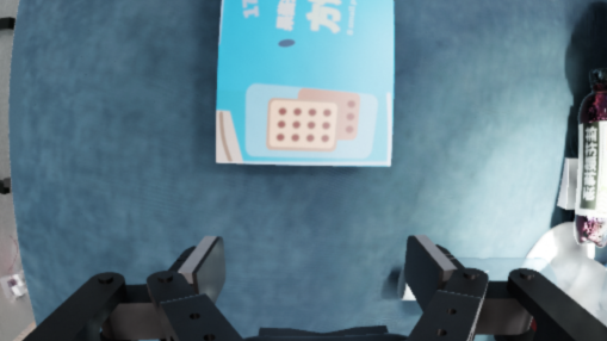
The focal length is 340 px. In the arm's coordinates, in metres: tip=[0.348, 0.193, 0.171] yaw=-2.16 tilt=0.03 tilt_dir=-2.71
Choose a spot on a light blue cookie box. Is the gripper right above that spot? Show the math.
Light blue cookie box: at (283, 55)
Going straight down, the gripper lands at: (305, 172)
Offset right in the picture ≈ -0.017 m
Offset up in the picture ≈ 0.101 m
Picture right, in the arm's axes = (cos(yaw), sin(yaw)) = (cos(-2.16), sin(-2.16)) = (-0.556, -0.831)
Picture up, in the arm's axes = (-sin(yaw), cos(yaw)) = (0.831, -0.556)
Move = offset right · picture right + offset up · picture up = -0.017 · (-0.556, -0.831) + 0.101 · (0.831, -0.556) = (0.093, -0.042) m
New position = tip + move = (0.348, 0.193) + (0.093, -0.042) = (0.441, 0.151) m
Length of the move = √(0.093² + (-0.042)²) = 0.102 m
Lined up (within 0.02 m)? 0.102 ≥ 0.02, so no
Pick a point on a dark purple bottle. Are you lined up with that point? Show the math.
Dark purple bottle: at (599, 208)
Going straight down, the gripper lands at: (305, 172)
Offset right in the picture ≈ 0.310 m
Offset up in the picture ≈ -0.039 m
Picture right, in the arm's axes = (cos(yaw), sin(yaw)) = (cos(-2.16), sin(-2.16)) = (-0.556, -0.831)
Picture up, in the arm's axes = (-sin(yaw), cos(yaw)) = (0.831, -0.556)
Move = offset right · picture right + offset up · picture up = 0.310 · (-0.556, -0.831) + (-0.039) · (0.831, -0.556) = (-0.205, -0.236) m
New position = tip + move = (0.348, 0.193) + (-0.205, -0.236) = (0.143, -0.043) m
Length of the move = √((-0.205)² + (-0.236)²) = 0.313 m
Lined up (within 0.02 m)? 0.313 ≥ 0.02, so no
